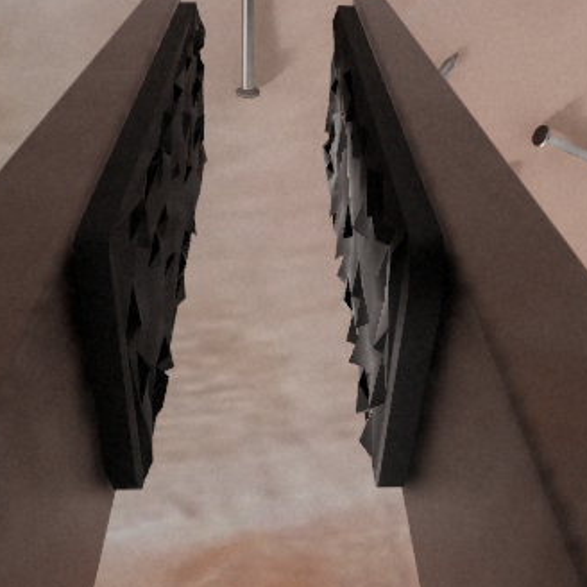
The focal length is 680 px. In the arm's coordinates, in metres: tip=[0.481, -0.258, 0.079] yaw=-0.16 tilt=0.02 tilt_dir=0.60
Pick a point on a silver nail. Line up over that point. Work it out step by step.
Silver nail: at (246, 22)
Going straight down, the gripper lands at: (265, 9)
Gap right in the image ≈ -0.004 m
Gap up in the image ≈ -0.002 m
Image right, in the arm's axes = (cos(yaw), sin(yaw)) = (cos(-0.16), sin(-0.16)) = (0.987, -0.159)
Image up, in the arm's axes = (-sin(yaw), cos(yaw)) = (0.159, 0.987)
Move = gap right * image right + gap up * image up = -0.004 * (0.987, -0.159) + (-0.002) * (0.159, 0.987) = (-0.004, -0.001) m
Goal = tip + move = (0.481, -0.258) + (-0.004, -0.001) = (0.477, -0.259) m
Length of the move = sqrt((-0.004)^2 + (-0.001)^2) = 0.004 m
Lined up before the move (within 0.02 m)? 0.004 < 0.02, so yes
